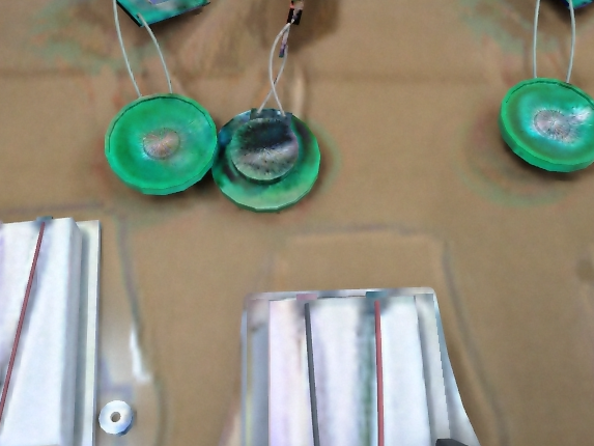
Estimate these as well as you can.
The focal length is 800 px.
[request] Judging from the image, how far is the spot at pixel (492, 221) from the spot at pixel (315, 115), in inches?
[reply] Straight line: 2.2 in.
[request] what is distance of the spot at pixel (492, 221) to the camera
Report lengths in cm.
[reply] The depth is 20.6 cm.
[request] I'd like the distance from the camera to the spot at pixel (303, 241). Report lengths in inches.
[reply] Somewhere near 8.0 in.
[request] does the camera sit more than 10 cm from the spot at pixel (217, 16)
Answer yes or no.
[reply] Yes
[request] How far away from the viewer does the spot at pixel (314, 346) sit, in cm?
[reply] 13.5 cm.
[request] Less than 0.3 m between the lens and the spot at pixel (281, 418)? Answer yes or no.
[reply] Yes
